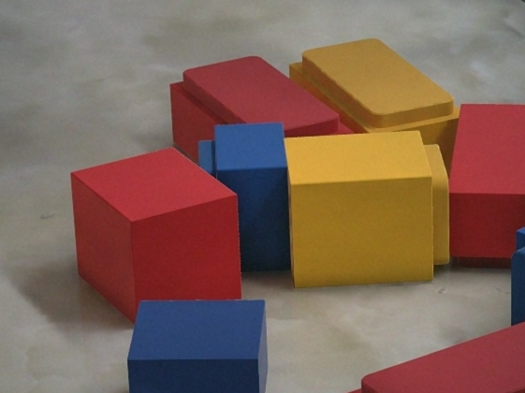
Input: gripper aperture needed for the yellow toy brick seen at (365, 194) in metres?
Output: Looks like 0.044 m.
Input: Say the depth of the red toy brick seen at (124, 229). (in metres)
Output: 0.670 m, roughly.
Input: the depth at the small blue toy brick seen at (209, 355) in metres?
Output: I'd estimate 0.612 m.
